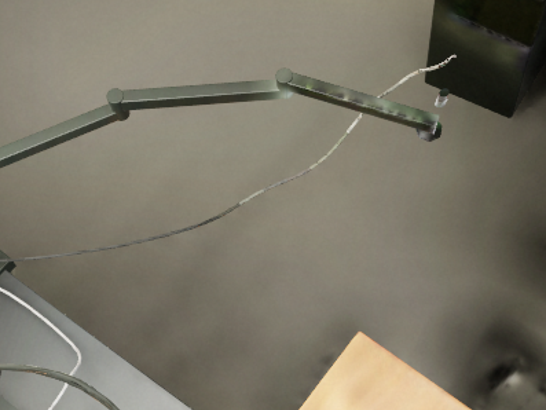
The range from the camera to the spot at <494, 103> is 264cm.
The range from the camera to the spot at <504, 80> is 254cm.
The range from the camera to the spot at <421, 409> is 160cm.
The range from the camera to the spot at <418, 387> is 162cm.
